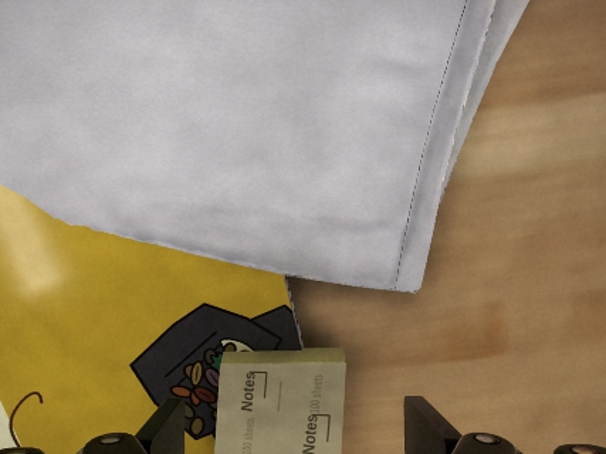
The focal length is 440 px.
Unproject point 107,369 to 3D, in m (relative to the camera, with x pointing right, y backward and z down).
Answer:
(-0.078, -0.174, 0.057)

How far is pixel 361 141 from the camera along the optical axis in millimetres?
150

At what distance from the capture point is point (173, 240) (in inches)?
6.24

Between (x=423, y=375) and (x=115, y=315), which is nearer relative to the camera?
(x=115, y=315)

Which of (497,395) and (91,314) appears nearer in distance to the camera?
(91,314)

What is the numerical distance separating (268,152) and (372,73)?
0.138 ft

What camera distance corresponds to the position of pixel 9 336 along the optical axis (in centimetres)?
16.8

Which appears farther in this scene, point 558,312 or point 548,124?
point 558,312

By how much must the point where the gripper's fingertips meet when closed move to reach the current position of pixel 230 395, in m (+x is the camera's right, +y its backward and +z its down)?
(-0.025, -0.018, -0.001)

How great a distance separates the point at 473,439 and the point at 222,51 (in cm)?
12.7

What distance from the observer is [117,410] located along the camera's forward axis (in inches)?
7.09

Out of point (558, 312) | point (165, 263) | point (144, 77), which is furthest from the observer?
point (558, 312)

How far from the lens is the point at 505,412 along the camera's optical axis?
0.204m

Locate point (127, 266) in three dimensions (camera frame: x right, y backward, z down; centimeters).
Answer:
(-6.5, -16.2, 1.4)

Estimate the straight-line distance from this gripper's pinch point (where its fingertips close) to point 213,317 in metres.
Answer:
0.048

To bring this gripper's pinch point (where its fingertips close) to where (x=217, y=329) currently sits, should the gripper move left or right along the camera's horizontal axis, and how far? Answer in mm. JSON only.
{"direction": "left", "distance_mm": 30}

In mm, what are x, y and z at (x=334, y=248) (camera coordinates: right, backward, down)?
(11, -161, 8)

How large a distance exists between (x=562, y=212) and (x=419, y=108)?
77mm

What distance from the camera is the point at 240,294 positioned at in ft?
0.547

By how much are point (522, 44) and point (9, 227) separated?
19.4 cm

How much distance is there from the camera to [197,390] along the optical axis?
0.179 m

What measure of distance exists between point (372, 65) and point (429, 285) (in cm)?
9.1

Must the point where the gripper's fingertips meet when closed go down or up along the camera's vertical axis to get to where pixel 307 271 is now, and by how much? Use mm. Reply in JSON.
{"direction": "up", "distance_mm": 49}

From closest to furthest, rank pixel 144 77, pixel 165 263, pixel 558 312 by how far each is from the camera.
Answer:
pixel 144 77 → pixel 165 263 → pixel 558 312

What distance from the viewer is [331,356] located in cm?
17.1

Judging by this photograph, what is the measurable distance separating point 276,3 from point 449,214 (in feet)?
0.328

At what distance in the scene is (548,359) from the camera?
197 mm
